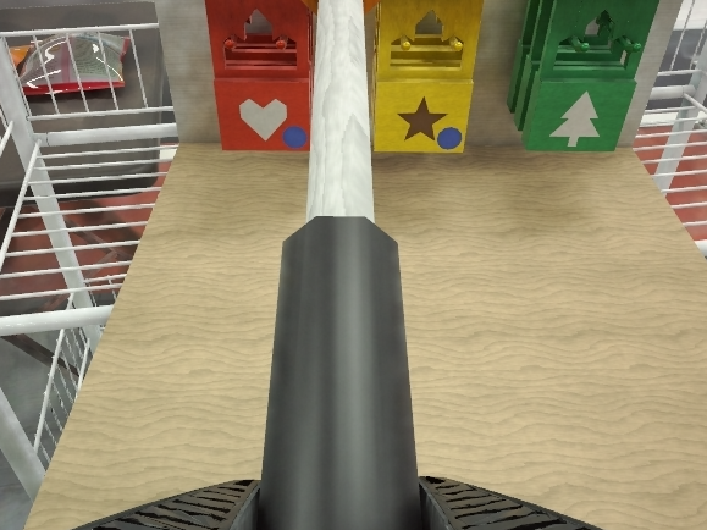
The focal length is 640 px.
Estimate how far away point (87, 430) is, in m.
0.335
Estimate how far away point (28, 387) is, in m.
1.538
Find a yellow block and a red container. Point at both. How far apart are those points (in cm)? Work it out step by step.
Yellow block: pixel (435, 108), depth ≈ 43.7 cm
Red container: pixel (271, 103), depth ≈ 43.6 cm
Offset across the image ≈ 11.2 cm
Depth offset = 43.7 - 43.6 = 0.1 cm
Total distance = √(offset across the image² + depth offset²) = √(11.2² + 0.1²) = 11.2 cm
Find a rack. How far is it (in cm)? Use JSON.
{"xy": [10, 431], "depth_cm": 47.1}
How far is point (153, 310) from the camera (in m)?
0.404
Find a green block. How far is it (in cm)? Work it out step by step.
Position in the image: (561, 104)
Edges: (540, 62), (636, 86)
Apparent size = √((636 - 540)² + (86 - 62)²) = 99 px
True size ≈ 6.7 cm
Distance from the camera = focal length × true size / apparent size = 640 × 6.7 / 99 = 43.3 cm
